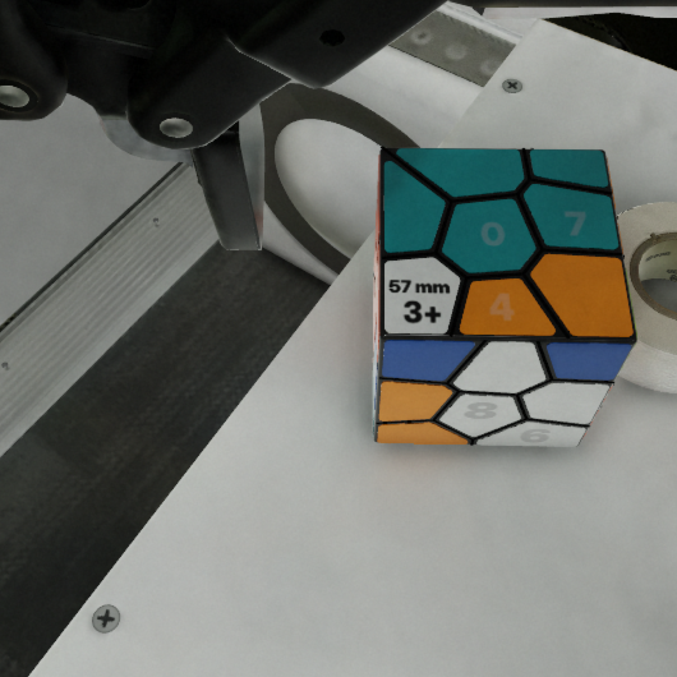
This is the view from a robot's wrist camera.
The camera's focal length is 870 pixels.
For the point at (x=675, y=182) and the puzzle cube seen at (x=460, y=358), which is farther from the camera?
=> the point at (x=675, y=182)
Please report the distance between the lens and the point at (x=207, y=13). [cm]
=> 9.4 cm
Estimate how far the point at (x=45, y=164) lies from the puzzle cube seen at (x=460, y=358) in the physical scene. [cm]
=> 100.9 cm
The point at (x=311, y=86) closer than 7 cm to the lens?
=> no
